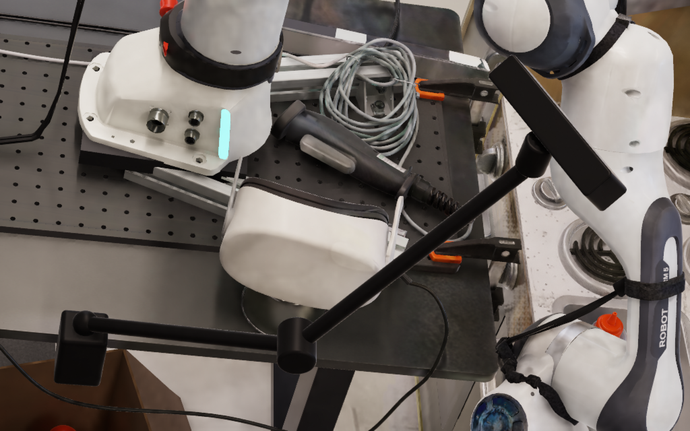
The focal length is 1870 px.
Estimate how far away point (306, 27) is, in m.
2.38
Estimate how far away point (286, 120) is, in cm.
219.6
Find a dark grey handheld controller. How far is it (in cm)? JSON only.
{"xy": [331, 147], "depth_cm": 219.9}
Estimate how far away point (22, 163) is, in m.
2.13
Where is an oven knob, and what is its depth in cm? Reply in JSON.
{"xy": [490, 165], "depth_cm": 258.4}
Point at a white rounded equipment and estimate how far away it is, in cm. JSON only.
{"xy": [279, 260], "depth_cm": 195.7}
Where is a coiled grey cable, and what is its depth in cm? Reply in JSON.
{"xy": [351, 67], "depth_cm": 227.0}
